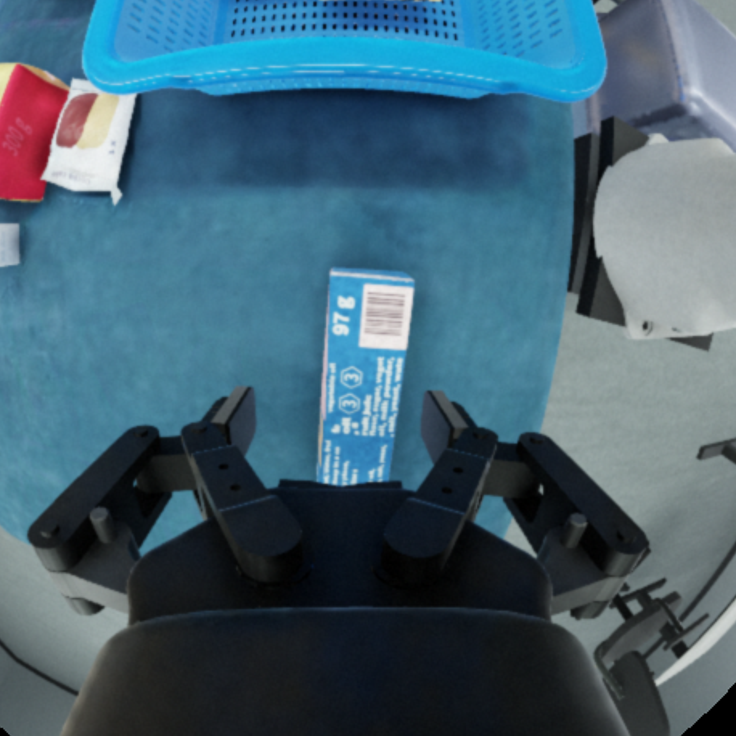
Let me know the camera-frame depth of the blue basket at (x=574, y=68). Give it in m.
0.110 metres
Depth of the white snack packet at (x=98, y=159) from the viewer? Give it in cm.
17.4 centimetres
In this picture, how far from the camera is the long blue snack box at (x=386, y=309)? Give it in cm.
20.3 centimetres
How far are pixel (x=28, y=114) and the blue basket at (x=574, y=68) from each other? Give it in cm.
35.9 centimetres
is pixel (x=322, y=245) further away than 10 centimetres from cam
yes
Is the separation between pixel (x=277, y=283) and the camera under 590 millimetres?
yes
